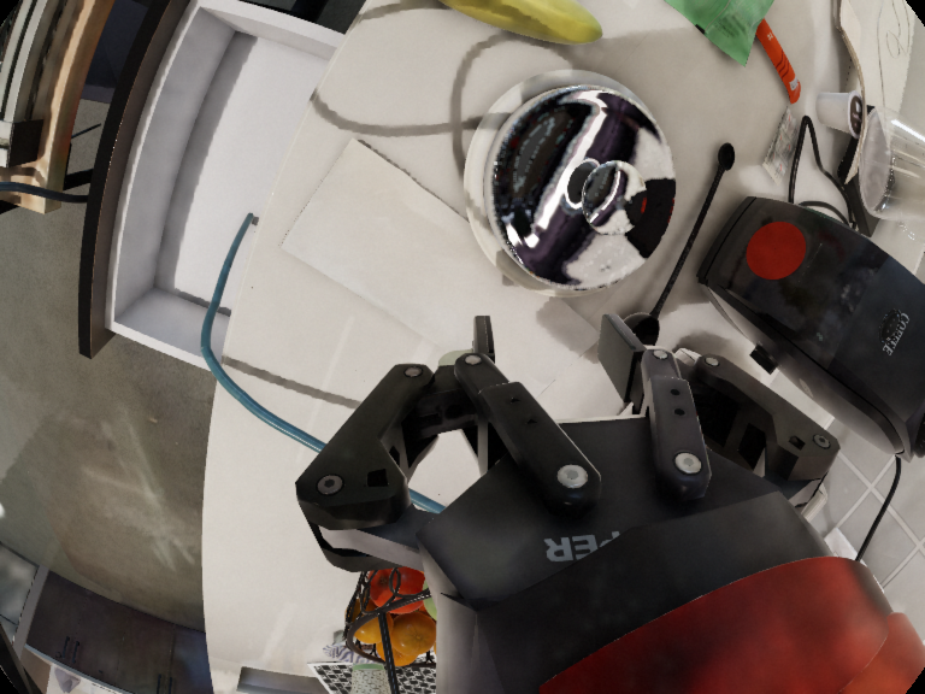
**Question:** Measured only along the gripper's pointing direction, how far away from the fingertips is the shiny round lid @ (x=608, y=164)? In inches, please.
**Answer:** 2.0 inches

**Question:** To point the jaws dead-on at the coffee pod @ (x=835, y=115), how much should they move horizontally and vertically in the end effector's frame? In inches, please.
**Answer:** right 12.8 inches; up 7.1 inches

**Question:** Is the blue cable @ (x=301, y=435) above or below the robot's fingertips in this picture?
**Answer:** below

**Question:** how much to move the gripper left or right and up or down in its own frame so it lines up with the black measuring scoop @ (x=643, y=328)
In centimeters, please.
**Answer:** right 11.1 centimeters; down 5.0 centimeters

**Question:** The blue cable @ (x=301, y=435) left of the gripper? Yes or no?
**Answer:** yes

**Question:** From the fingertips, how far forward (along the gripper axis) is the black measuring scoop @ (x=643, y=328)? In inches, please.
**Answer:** 4.9 inches

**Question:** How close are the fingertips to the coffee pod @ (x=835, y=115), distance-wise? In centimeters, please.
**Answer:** 39.6 centimeters

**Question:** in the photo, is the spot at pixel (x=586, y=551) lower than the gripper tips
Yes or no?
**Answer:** yes

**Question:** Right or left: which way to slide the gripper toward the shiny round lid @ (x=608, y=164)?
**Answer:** right

